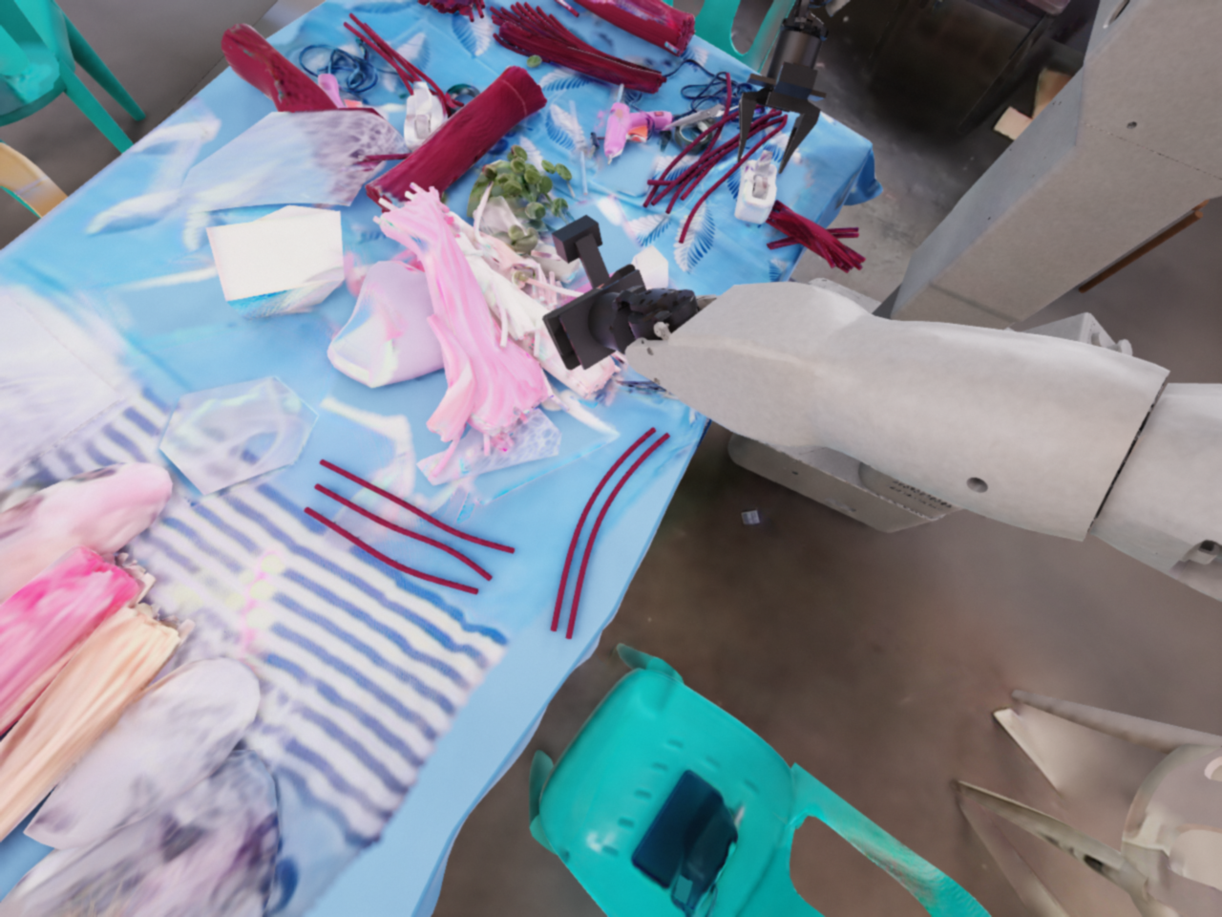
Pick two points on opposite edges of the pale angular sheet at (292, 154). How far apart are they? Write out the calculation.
True size ≈ 13.2 cm
Opposite edges: (290, 111), (295, 203)
Size in pixels = √((295 - 290)² + (203 - 111)²) = 92 px
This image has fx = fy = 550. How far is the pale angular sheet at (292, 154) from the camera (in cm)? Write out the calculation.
Depth = focal length × true size / size in pixels = 550 × 13.2 / 92 = 78.9 cm
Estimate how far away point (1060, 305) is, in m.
1.758
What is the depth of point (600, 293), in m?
0.578
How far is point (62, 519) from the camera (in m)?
0.656
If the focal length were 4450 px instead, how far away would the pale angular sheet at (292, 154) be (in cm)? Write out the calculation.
Depth = focal length × true size / size in pixels = 4450 × 13.2 / 92 = 638.5 cm
